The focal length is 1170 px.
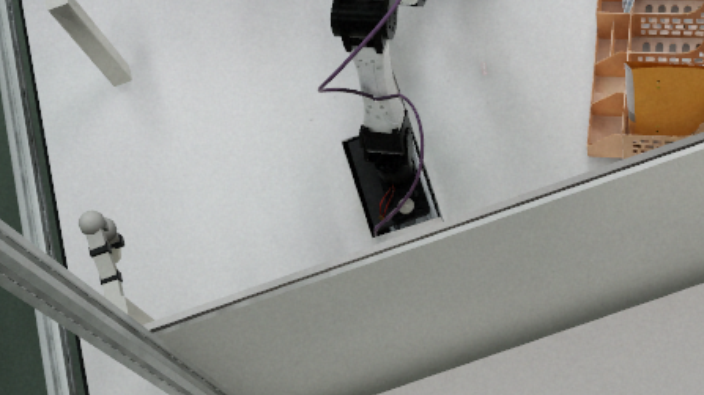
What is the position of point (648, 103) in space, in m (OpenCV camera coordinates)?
(0.480, -0.153, 1.871)

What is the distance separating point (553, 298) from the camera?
187.5cm

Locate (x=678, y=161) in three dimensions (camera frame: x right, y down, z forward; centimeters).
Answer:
(43.2, -4.8, 152.6)

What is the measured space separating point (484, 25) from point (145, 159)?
27.21 inches

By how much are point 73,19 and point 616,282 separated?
3.482 feet

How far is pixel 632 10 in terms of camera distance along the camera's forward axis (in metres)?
2.074

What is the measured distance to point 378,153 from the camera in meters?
2.059

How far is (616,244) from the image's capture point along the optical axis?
1738 millimetres

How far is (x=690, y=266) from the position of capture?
6.299 ft

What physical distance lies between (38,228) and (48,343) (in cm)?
22.9

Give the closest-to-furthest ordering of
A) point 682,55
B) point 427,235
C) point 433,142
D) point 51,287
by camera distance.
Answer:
point 51,287
point 427,235
point 682,55
point 433,142

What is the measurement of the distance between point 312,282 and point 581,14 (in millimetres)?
900

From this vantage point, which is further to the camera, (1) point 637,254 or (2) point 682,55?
(2) point 682,55

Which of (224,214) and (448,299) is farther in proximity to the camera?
(224,214)

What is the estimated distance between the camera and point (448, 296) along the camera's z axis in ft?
5.717

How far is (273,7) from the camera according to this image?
7.650ft

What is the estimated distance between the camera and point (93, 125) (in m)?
2.317
